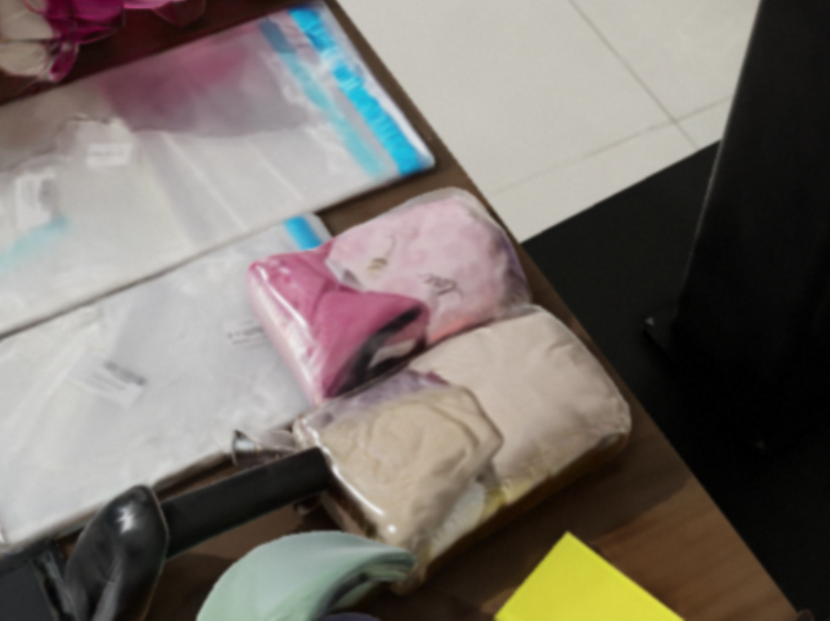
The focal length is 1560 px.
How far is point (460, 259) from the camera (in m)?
1.076
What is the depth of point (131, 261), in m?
1.137
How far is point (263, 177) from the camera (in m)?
1.194
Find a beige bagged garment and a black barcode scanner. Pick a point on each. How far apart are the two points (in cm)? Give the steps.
Beige bagged garment: at (393, 479), depth ≈ 97.2 cm
Black barcode scanner: at (117, 560), depth ≈ 91.8 cm
Offset across the image ≈ 16.6 cm
Depth offset = 97.2 - 91.8 = 5.4 cm
Distance = √(offset across the image² + depth offset²) = √(16.6² + 5.4²) = 17.5 cm
